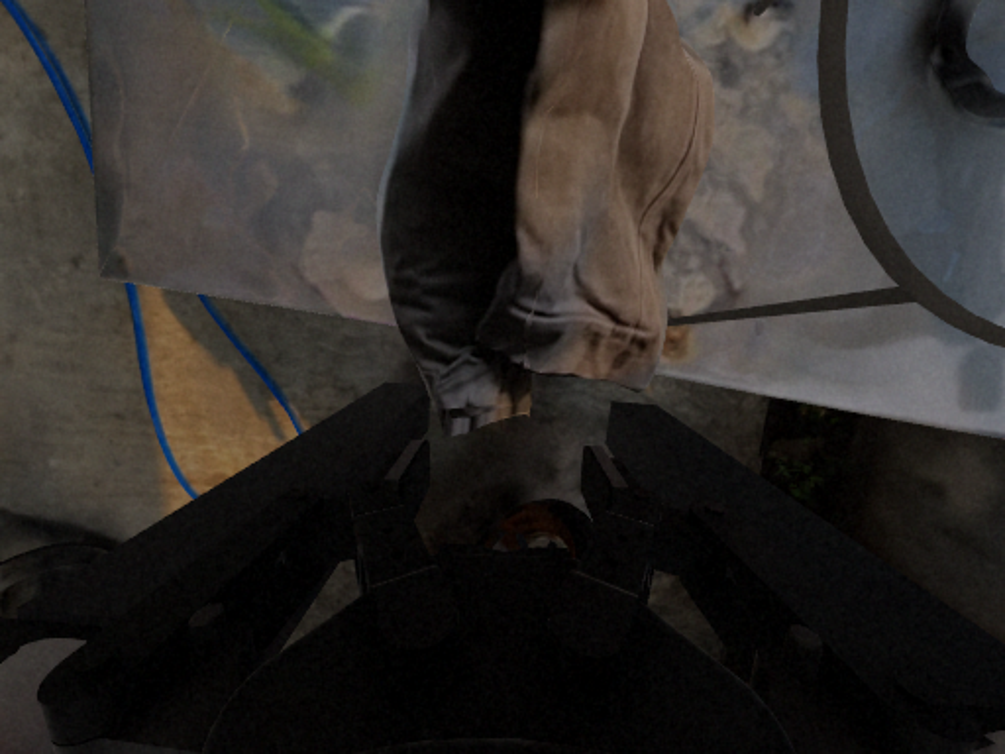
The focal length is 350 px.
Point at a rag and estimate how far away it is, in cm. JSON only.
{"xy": [495, 275], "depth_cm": 13.6}
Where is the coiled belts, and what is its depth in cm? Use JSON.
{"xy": [945, 65], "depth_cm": 18.2}
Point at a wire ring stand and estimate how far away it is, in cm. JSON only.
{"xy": [933, 295], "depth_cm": 9.0}
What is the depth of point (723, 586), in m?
0.098
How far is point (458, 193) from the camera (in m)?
0.114
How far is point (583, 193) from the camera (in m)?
0.128
